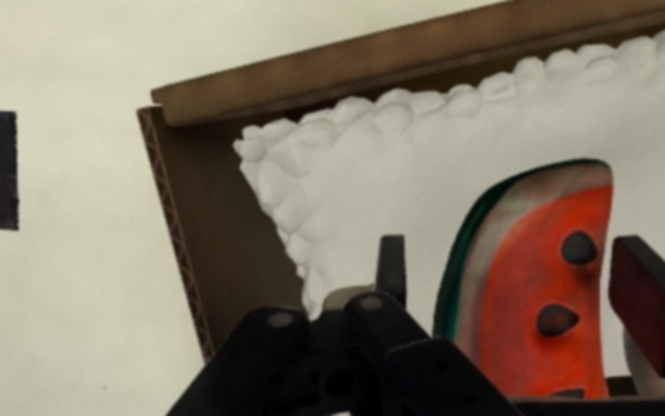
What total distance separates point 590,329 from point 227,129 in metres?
0.116

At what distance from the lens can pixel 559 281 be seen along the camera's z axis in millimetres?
150

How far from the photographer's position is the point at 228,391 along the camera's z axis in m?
0.097

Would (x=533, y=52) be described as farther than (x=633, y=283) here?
Yes

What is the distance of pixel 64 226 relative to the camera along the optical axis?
25.4 centimetres

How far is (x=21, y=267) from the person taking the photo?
26.1cm

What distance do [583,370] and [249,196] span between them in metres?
0.105

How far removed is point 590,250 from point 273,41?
0.140m

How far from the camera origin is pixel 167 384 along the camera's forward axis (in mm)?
260

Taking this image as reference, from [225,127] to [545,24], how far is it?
0.283 ft

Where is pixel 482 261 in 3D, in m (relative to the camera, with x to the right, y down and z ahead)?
(0.042, 0.015, 0.156)

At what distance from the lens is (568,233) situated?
151 mm

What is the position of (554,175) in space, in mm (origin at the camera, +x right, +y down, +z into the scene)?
(61, -9, 151)

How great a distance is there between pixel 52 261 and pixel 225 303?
156 millimetres

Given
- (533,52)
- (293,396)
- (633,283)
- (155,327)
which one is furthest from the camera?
(155,327)

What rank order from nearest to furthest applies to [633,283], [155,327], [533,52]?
1. [633,283]
2. [533,52]
3. [155,327]

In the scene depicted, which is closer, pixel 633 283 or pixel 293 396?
pixel 293 396

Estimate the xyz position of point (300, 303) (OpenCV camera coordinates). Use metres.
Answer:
(-0.010, 0.031, 0.189)

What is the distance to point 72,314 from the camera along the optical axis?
26.1 cm

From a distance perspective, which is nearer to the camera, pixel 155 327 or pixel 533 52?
pixel 533 52

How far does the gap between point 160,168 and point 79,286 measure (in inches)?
6.43

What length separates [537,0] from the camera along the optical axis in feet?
0.325

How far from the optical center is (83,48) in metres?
0.238
